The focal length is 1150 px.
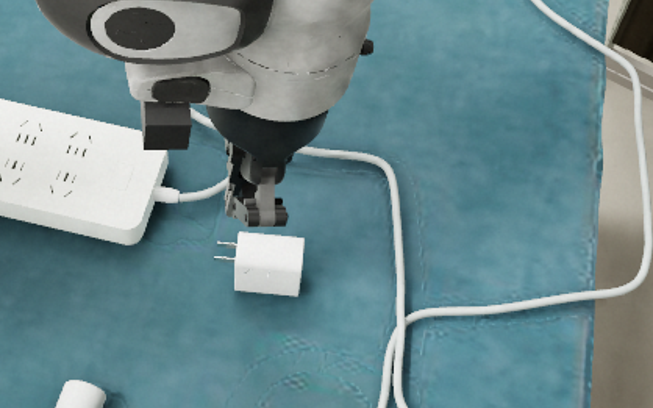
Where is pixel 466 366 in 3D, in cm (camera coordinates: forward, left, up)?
(88.8, -10.8, -12.5)

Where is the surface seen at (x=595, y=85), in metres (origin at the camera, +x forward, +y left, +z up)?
(1.039, -0.244, 0.107)

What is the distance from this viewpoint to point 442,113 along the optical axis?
3.312 feet

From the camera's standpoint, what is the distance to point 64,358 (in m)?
0.86

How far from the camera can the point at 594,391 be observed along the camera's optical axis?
1614mm

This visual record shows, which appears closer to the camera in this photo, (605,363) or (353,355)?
(353,355)

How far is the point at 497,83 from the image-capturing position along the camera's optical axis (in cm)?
103.1

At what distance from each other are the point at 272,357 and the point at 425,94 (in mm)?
286

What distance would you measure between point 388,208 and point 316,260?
0.257 ft

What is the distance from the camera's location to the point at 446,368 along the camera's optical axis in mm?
886

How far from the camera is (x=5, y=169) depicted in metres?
0.91

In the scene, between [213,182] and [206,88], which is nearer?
[206,88]

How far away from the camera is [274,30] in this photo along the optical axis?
573 millimetres

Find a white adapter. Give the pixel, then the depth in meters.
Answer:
(272, 274), 0.873 meters

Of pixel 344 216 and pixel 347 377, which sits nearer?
pixel 347 377

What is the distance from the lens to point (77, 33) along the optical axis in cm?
53.6

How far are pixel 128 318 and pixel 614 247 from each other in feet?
3.39

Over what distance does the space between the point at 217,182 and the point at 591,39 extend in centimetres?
37.2
